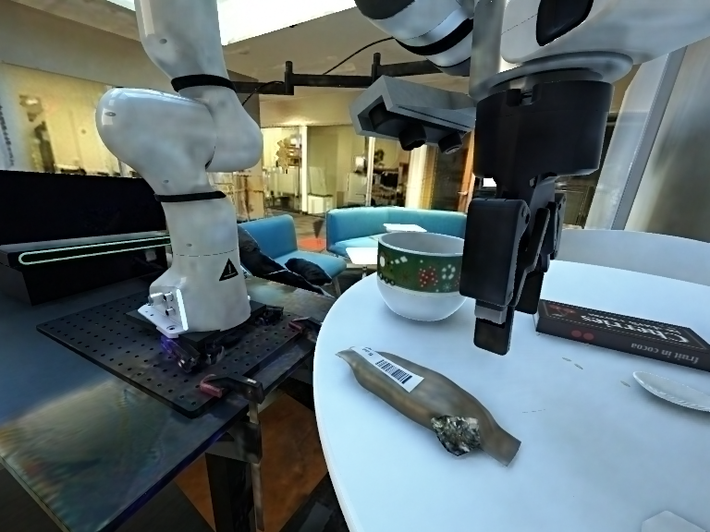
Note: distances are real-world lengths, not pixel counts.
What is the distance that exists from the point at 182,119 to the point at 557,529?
0.561m

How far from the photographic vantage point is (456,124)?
247 millimetres

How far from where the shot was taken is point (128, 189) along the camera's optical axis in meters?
0.824

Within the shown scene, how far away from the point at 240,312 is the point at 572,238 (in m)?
1.050

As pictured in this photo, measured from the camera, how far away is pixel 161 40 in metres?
0.413

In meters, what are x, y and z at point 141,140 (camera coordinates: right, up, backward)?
(-0.282, 0.166, -0.395)

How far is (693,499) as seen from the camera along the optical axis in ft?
0.566

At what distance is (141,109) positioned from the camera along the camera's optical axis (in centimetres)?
38.8

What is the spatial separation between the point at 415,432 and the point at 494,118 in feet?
0.695

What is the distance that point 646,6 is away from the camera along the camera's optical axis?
4.30 inches

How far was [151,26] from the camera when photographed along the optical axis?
0.408m

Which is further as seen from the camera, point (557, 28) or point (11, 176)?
point (11, 176)

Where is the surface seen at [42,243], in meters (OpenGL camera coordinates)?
(-0.746, 0.054, -0.712)

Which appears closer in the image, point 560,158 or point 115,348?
point 560,158

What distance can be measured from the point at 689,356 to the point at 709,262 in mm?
819

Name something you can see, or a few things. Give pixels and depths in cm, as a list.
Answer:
- dark long package [599, 322]: 33.7 cm
- white spoon [684, 397]: 24.9 cm
- brown wrapped bar [475, 425]: 19.8 cm

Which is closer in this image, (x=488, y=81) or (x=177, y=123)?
(x=488, y=81)

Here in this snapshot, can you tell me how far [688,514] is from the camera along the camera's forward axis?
16.4 cm
